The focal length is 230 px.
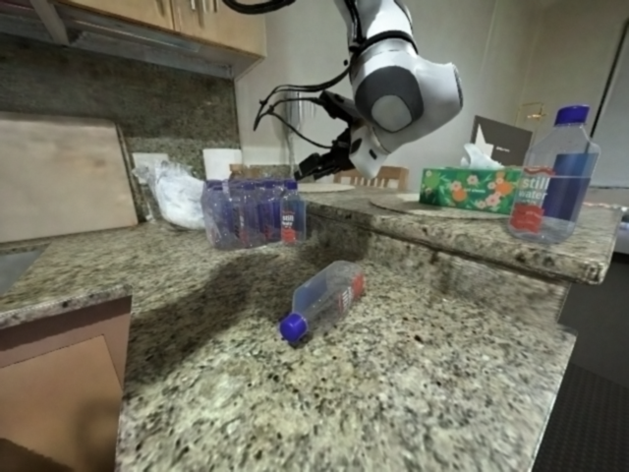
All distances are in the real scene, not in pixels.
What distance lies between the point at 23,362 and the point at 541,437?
75.8cm

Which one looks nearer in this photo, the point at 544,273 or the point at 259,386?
the point at 259,386

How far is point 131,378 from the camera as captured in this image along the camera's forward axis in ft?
0.854

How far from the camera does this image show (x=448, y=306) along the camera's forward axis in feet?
1.267

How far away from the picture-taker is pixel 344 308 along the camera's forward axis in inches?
13.53

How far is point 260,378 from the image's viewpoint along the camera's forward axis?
0.259 metres

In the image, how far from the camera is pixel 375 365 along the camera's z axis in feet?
0.901

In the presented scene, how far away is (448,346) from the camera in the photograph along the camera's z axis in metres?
0.302

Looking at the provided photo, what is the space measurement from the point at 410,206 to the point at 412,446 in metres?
0.485

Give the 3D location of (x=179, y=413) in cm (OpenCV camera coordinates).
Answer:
(-13.0, 17.1, 22.3)

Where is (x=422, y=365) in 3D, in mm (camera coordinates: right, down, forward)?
(127, 153, 274)

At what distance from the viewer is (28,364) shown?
423 millimetres

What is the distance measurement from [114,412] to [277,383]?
55.4 cm

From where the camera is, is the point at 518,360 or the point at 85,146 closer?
the point at 518,360

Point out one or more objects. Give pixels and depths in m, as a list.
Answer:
- woven placemat [397,202]: 0.653 m
- water bottle [563,164]: 0.298 m
- green tissue box [450,191]: 0.568 m
- white plastic bag [173,191]: 0.752 m

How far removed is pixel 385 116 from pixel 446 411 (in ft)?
1.203

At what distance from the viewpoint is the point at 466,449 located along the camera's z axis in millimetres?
193

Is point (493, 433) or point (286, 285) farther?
point (286, 285)
